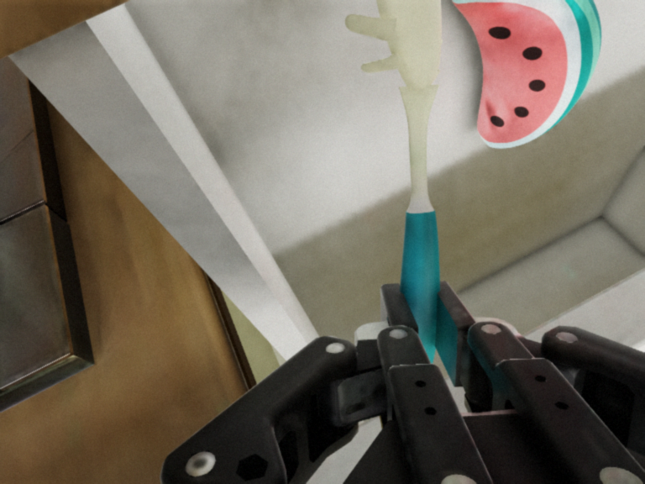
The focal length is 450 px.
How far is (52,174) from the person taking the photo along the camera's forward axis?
0.359 m

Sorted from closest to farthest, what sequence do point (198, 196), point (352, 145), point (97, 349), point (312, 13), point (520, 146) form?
point (198, 196) → point (312, 13) → point (352, 145) → point (97, 349) → point (520, 146)

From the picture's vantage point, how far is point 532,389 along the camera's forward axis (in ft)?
0.307

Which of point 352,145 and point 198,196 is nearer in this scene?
point 198,196

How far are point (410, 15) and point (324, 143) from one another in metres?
0.132

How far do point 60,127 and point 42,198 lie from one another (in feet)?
0.372

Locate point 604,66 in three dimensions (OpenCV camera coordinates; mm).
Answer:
(195, -121, 315)

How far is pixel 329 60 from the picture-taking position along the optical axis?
21.1 cm

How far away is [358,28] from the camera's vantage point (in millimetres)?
124

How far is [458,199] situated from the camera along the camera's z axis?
1.210 ft

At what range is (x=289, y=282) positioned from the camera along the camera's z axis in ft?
1.156

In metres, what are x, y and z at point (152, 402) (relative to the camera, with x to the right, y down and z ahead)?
(-0.098, 0.093, 0.261)

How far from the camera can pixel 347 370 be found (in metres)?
0.117

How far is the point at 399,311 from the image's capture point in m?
0.146

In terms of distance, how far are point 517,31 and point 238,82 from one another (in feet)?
0.411

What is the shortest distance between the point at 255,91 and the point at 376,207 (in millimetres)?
144

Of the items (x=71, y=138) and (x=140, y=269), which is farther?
(x=71, y=138)

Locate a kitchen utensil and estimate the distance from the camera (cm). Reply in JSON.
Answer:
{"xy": [405, 39], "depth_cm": 12.4}
